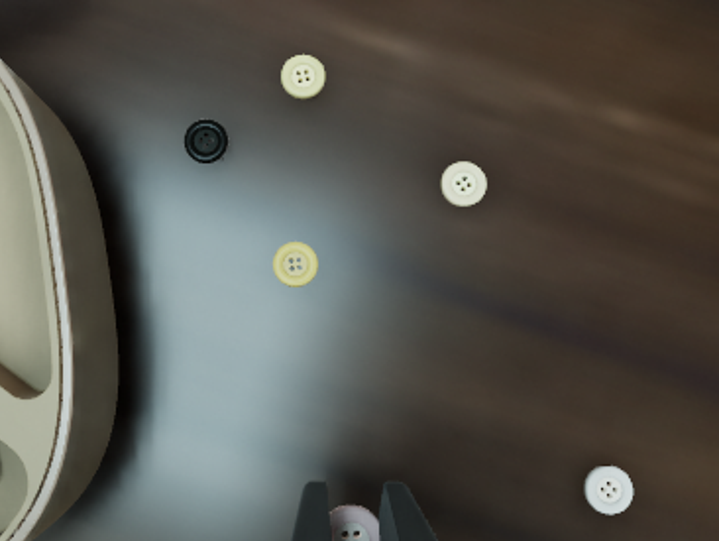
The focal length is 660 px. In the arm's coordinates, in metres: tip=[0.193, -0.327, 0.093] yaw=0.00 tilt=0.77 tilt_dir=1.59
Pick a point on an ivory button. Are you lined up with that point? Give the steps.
Ivory button: at (470, 170)
Where the gripper would land if lowered vertically: (333, 448)
Gap right in the picture: about 0.034 m
Gap up in the picture: about 0.068 m
Picture right, in the arm's axes = (cos(yaw), sin(yaw)) = (cos(0.00), sin(0.00)) = (1.000, 0.000)
Picture up, in the arm's axes = (-sin(yaw), cos(yaw)) = (0.000, 1.000)
Move = gap right * picture right + gap up * picture up = 0.034 * (1.000, 0.000) + 0.068 * (0.000, 1.000) = (0.034, 0.068) m
Target = tip + move = (0.193, -0.327) + (0.034, 0.068) = (0.227, -0.259) m
Length of the move = sqrt(0.034^2 + 0.068^2) = 0.076 m
Lined up (within 0.02 m)? 0.076 >= 0.02, so no
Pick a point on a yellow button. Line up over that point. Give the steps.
Yellow button: at (313, 262)
Where the gripper would land if lowered vertically: (333, 448)
Gap right in the picture: about -0.005 m
Gap up in the picture: about 0.045 m
Picture right, in the arm's axes = (cos(yaw), sin(yaw)) = (cos(0.00), sin(0.00)) = (1.000, 0.000)
Picture up, in the arm's axes = (-sin(yaw), cos(yaw)) = (0.000, 1.000)
Move = gap right * picture right + gap up * picture up = -0.005 * (1.000, 0.000) + 0.045 * (0.000, 1.000) = (-0.005, 0.045) m
Target = tip + move = (0.193, -0.327) + (-0.005, 0.045) = (0.188, -0.282) m
Length of the move = sqrt((-0.005)^2 + 0.045^2) = 0.045 m
Lined up already (within 0.02 m)? 0.045 >= 0.02, so no
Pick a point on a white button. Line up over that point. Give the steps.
White button: at (621, 486)
Where the gripper would land if lowered vertically: (333, 448)
Gap right in the picture: about 0.068 m
Gap up in the picture: about -0.008 m
Picture right, in the arm's axes = (cos(yaw), sin(yaw)) = (cos(0.00), sin(0.00)) = (1.000, 0.000)
Picture up, in the arm's axes = (-sin(yaw), cos(yaw)) = (0.000, 1.000)
Move = gap right * picture right + gap up * picture up = 0.068 * (1.000, 0.000) + (-0.008) * (0.000, 1.000) = (0.068, -0.008) m
Target = tip + move = (0.193, -0.327) + (0.068, -0.008) = (0.261, -0.335) m
Length of the move = sqrt(0.068^2 + (-0.008)^2) = 0.068 m
Lined up already (within 0.02 m)? 0.068 >= 0.02, so no
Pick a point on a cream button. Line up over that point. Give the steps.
Cream button: at (313, 65)
Where the gripper would land if lowered vertically: (333, 448)
Gap right in the picture: about -0.005 m
Gap up in the picture: about 0.094 m
Picture right, in the arm's axes = (cos(yaw), sin(yaw)) = (cos(0.00), sin(0.00)) = (1.000, 0.000)
Picture up, in the arm's axes = (-sin(yaw), cos(yaw)) = (0.000, 1.000)
Move = gap right * picture right + gap up * picture up = -0.005 * (1.000, 0.000) + 0.094 * (0.000, 1.000) = (-0.005, 0.094) m
Target = tip + move = (0.193, -0.327) + (-0.005, 0.094) = (0.188, -0.233) m
Length of the move = sqrt((-0.005)^2 + 0.094^2) = 0.094 m
Lined up already (within 0.02 m)? 0.094 >= 0.02, so no
